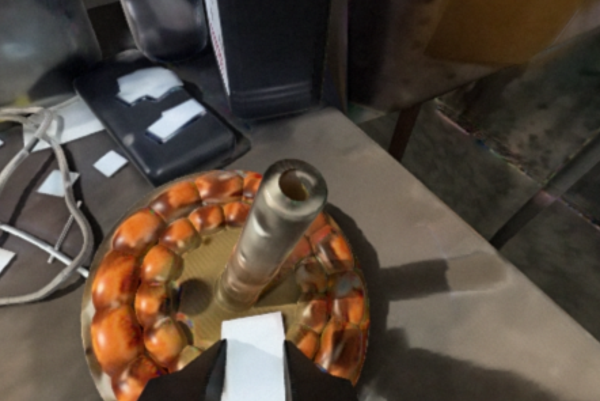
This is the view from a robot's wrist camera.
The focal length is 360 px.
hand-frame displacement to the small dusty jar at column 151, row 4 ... 90mm left, 189mm up, 187mm forward
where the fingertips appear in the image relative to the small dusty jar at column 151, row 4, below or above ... below
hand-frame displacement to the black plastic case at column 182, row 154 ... 52mm left, 65mm up, 130mm forward
